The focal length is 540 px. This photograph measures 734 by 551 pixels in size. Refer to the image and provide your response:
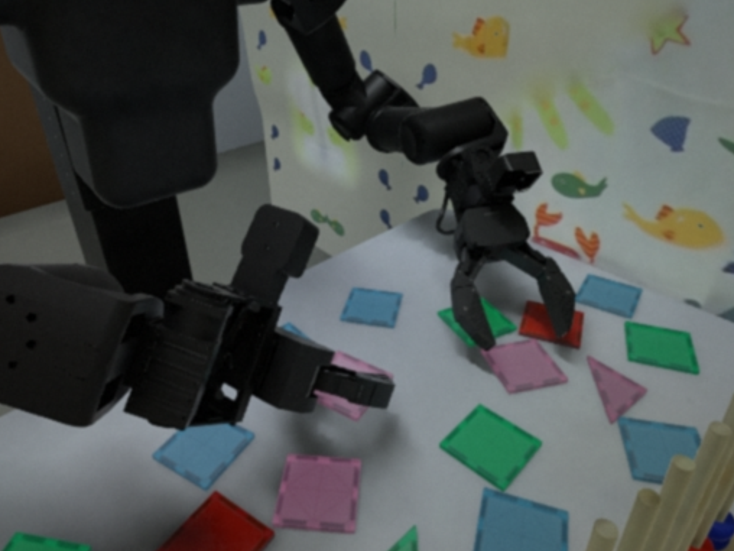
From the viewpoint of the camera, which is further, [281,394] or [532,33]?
[532,33]

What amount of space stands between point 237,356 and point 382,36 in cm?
74.6

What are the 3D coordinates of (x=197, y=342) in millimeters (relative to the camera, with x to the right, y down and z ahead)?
(-113, 44, 355)

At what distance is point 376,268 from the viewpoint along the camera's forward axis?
2.793 feet

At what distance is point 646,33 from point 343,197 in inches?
30.47

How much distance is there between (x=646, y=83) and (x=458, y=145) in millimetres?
242

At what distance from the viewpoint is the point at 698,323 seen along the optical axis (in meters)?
0.738

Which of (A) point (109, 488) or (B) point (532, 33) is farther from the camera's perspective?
(B) point (532, 33)

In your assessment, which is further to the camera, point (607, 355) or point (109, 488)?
point (607, 355)

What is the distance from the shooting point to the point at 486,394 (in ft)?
2.071

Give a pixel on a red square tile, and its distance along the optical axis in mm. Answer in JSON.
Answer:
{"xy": [214, 531], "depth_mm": 484}

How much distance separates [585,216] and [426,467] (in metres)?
0.489

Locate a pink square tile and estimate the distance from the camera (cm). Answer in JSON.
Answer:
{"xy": [311, 498], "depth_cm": 51.3}

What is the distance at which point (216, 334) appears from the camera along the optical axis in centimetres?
36.8

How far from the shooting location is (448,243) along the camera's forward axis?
2.998 ft

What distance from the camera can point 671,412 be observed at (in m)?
0.610

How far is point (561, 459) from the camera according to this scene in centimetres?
55.9

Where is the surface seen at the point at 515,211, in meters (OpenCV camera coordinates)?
(0.185, -0.081, 0.686)

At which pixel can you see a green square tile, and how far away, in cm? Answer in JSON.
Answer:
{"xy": [494, 434], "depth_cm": 57.7}

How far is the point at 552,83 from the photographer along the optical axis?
2.520 ft
